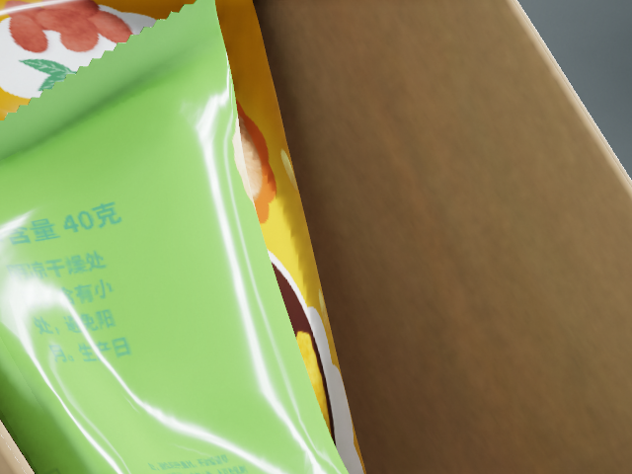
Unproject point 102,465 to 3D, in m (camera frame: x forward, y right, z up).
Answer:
(0.438, -0.045, -0.048)

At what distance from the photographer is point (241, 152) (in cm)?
49.6

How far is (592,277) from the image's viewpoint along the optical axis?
0.561 meters

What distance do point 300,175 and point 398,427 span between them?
0.264ft

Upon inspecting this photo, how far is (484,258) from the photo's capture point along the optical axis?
583 mm

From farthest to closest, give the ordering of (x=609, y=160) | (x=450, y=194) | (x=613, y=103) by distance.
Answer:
(x=613, y=103) → (x=450, y=194) → (x=609, y=160)

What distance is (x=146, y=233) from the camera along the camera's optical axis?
0.472 m

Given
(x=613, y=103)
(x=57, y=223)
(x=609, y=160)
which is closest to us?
(x=57, y=223)

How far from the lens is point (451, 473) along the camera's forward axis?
0.616 metres

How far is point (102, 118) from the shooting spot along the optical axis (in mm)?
490

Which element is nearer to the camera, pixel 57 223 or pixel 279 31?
pixel 57 223

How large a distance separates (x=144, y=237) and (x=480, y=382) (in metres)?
0.158

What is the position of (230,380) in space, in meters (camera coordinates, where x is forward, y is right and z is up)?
(0.476, -0.019, -0.033)

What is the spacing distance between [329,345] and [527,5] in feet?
0.926

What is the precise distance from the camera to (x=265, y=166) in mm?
558

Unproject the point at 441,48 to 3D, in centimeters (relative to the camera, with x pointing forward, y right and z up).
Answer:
(57.0, 3.4, 5.1)

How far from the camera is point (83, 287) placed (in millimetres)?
463

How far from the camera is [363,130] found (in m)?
0.597

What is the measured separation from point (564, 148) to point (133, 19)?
0.120m

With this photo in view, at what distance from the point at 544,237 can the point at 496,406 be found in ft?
0.188

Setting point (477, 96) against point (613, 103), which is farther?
point (613, 103)

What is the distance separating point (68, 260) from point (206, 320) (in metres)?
0.035
